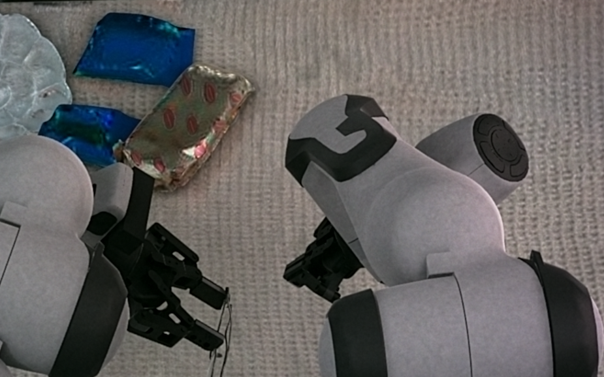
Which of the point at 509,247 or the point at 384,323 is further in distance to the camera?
the point at 509,247

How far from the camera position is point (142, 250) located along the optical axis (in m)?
3.084

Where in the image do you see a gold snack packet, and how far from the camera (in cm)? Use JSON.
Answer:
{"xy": [213, 105], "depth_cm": 333.9}

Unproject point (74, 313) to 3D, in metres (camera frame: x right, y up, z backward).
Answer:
(-0.183, -0.100, -2.504)

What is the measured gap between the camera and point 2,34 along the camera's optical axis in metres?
3.424

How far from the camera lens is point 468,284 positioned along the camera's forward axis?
239.3 centimetres

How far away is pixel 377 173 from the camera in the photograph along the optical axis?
2.575 meters

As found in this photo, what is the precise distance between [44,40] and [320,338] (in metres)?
1.087

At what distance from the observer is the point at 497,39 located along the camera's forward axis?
3428 millimetres

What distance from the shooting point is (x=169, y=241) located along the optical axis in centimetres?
311.7

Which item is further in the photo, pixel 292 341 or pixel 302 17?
pixel 302 17

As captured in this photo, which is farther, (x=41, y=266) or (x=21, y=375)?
(x=21, y=375)

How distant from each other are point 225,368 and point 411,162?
0.679m

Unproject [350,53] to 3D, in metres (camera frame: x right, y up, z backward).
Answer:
(0.053, 0.147, -3.419)

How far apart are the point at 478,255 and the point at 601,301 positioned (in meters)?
0.826

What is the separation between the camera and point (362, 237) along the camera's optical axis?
2556mm

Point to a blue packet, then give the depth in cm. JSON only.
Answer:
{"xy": [119, 39], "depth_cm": 340.6}

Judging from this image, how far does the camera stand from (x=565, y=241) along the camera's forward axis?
3281 mm

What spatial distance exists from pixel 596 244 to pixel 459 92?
0.242 m
